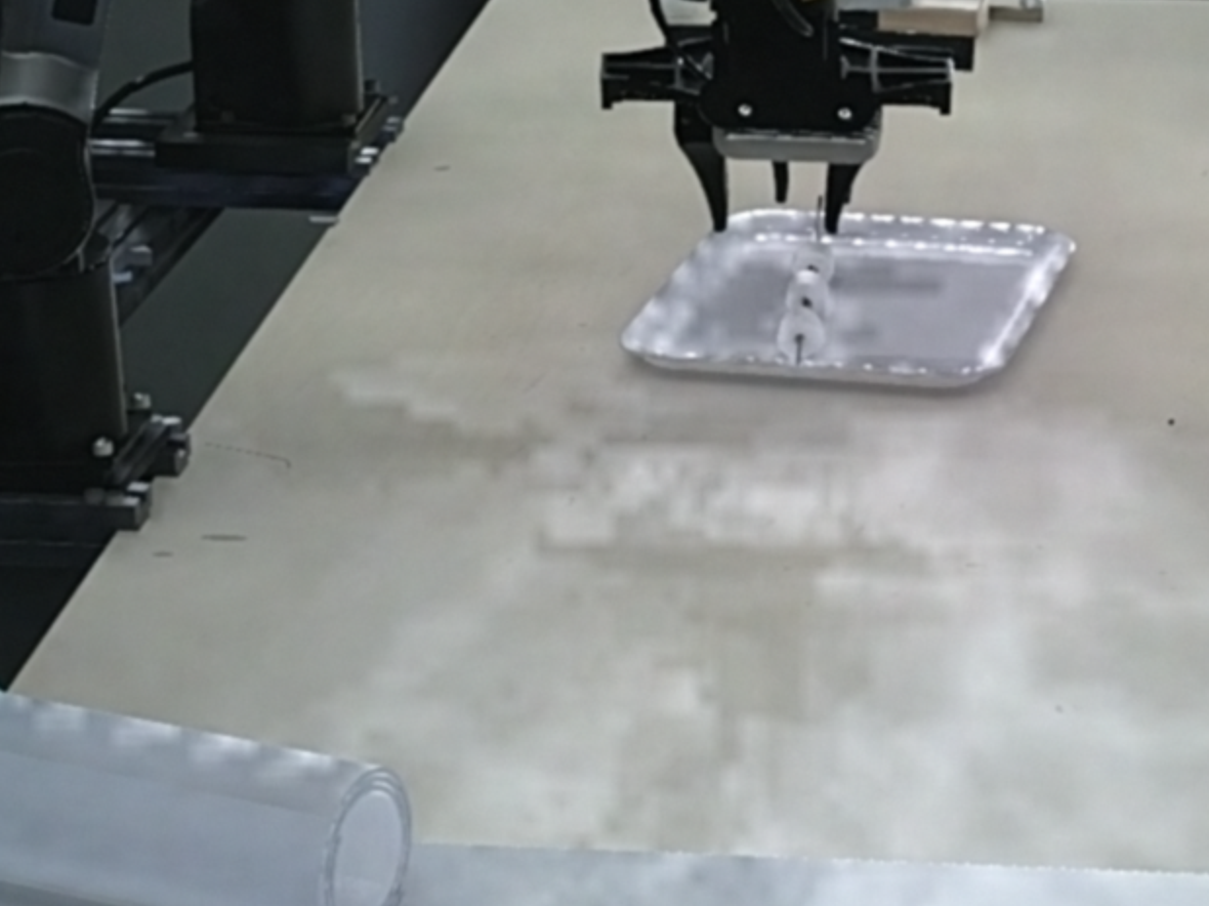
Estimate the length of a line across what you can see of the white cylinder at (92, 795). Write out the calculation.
True size ≈ 6.6 cm
Edges: (70, 896), (111, 714)
Size in the image = √((111 - 70)² + (896 - 714)²) = 187 px
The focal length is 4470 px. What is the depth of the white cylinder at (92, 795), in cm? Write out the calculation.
Depth = focal length · true size / size in the image = 4470 · 6.6 / 187 = 157.8 cm
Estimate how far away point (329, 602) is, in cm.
190.7
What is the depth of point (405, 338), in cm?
225.8
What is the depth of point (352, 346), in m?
2.246
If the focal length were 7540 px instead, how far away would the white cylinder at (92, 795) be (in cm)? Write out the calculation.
Depth = focal length · true size / size in the image = 7540 · 6.6 / 187 = 266.1 cm
